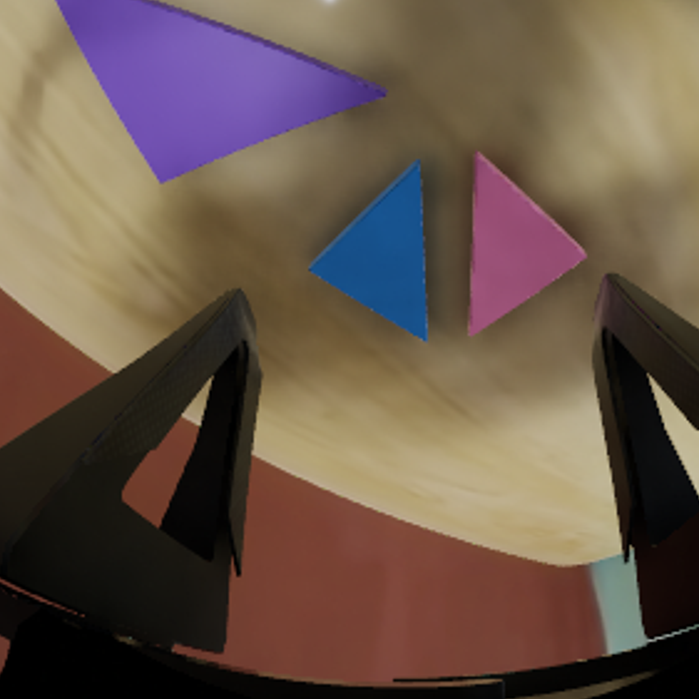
> Camera distance of the spot at pixel (456, 170) (cm)? Round it. Number only.
9
> closer one? the spot at pixel (411, 317) / the spot at pixel (546, 88)
spot at pixel (546, 88)
> Nearer to camera: the spot at pixel (543, 503), or the spot at pixel (406, 324)?
spot at pixel (406, 324)
> Tell me how far into the scene the spot at pixel (11, 152) sits, measured from the camera. Use cm. Round it. Number only.
10
> How far off is the spot at pixel (406, 324) from the spot at pixel (53, 297) (cm)? Round it. Number only.
12
